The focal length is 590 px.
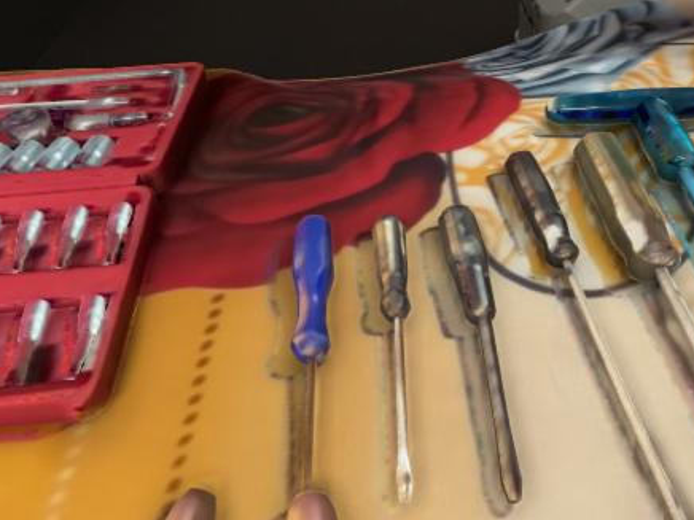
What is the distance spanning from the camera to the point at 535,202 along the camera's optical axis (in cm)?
27.9

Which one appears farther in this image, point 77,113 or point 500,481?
point 77,113

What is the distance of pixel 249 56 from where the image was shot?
1.592 metres

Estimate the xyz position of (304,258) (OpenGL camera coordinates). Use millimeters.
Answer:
(-18, 1, -263)

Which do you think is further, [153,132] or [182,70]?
[182,70]

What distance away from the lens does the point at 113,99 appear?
367 mm

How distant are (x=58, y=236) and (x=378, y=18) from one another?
154.2cm

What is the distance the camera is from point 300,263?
10.29 inches

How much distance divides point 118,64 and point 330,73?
2.067 feet

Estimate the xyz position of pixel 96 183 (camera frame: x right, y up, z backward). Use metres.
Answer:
(-0.130, 0.040, -0.314)

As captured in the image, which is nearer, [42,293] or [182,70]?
[42,293]

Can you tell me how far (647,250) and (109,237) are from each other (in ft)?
0.789

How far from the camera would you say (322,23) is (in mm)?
1683

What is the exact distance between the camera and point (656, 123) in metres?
0.307

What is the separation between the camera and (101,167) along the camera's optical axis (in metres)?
0.323

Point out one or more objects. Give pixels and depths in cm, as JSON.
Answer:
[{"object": "dark handled long screwdriver", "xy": [524, 180], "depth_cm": 29.0}, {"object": "small screwdriver", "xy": [387, 229], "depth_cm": 27.5}, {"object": "large long screwdriver", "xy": [616, 174], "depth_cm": 27.7}]

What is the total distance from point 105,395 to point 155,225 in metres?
0.095

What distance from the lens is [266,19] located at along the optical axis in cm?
174.8
